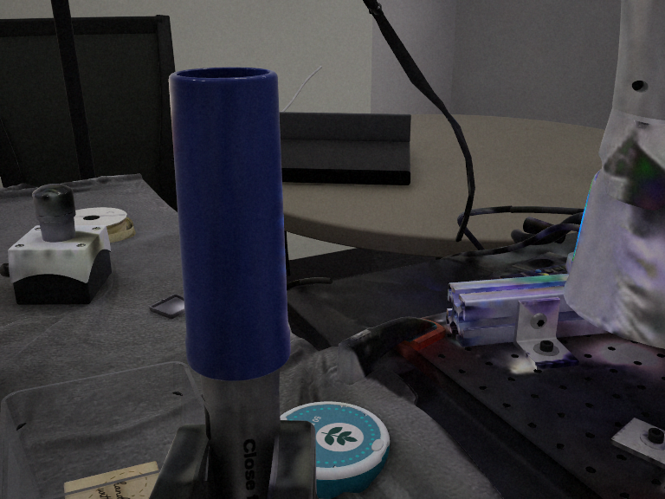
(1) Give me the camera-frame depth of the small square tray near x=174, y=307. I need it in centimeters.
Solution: about 66.0 centimeters
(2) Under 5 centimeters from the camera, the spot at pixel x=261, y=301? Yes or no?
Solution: no
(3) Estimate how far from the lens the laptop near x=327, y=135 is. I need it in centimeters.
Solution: about 134.6 centimeters
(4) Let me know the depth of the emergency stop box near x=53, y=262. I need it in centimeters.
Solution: about 65.4 centimeters
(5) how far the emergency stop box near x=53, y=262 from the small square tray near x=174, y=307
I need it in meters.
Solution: about 0.119 meters
